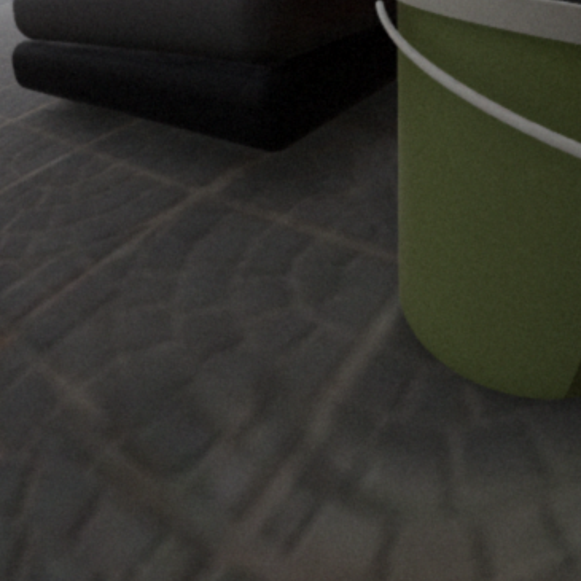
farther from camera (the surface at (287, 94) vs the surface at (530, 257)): The surface at (287, 94)
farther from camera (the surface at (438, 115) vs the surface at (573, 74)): The surface at (438, 115)
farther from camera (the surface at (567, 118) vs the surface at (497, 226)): The surface at (497, 226)
